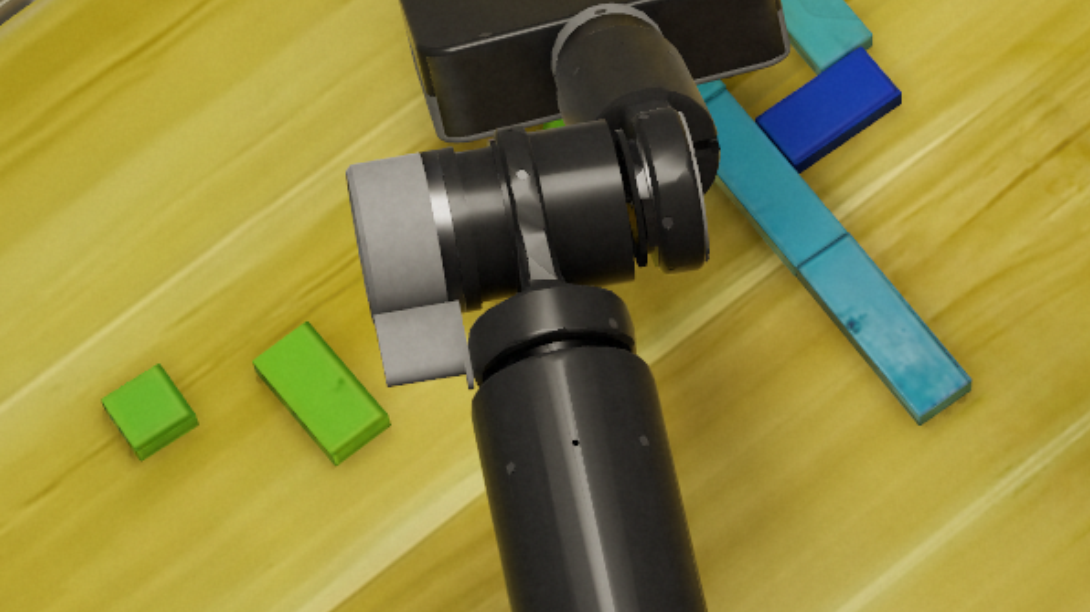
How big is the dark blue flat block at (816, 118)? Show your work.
Physical span ≈ 5.9 cm
Edges: (775, 147), (883, 73)
Span in pixels = √((883 - 775)² + (147 - 73)²) = 131 px
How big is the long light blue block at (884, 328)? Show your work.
Physical span ≈ 9.0 cm
Edges: (819, 250), (948, 406)
Span in pixels = √((948 - 819)² + (406 - 250)²) = 202 px
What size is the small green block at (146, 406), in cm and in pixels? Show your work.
Physical span ≈ 3.2 cm
Edges: (129, 381), (171, 443)
Span in pixels = √((171 - 129)² + (443 - 381)²) = 75 px
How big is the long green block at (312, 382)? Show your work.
Physical span ≈ 6.0 cm
Edges: (278, 341), (365, 445)
Span in pixels = √((365 - 278)² + (445 - 341)²) = 136 px
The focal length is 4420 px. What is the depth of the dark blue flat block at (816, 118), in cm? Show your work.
Distance = focal length × physical span / span in pixels = 4420 × 5.9 / 131 = 199.1 cm
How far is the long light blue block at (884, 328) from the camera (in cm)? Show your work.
Distance = focal length × physical span / span in pixels = 4420 × 9.0 / 202 = 196.9 cm
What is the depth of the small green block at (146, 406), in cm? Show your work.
Distance = focal length × physical span / span in pixels = 4420 × 3.2 / 75 = 188.6 cm
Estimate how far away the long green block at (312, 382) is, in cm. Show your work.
Distance = focal length × physical span / span in pixels = 4420 × 6.0 / 136 = 195.0 cm
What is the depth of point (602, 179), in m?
1.556
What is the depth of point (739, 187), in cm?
191.9
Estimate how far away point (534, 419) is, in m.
1.512
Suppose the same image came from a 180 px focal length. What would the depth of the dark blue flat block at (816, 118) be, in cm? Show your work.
Distance = focal length × physical span / span in pixels = 180 × 5.9 / 131 = 8.1 cm
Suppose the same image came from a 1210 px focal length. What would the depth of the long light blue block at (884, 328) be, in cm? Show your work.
Distance = focal length × physical span / span in pixels = 1210 × 9.0 / 202 = 53.9 cm
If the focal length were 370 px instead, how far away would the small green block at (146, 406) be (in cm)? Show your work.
Distance = focal length × physical span / span in pixels = 370 × 3.2 / 75 = 15.8 cm
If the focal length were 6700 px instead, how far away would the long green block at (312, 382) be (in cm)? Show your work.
Distance = focal length × physical span / span in pixels = 6700 × 6.0 / 136 = 295.6 cm
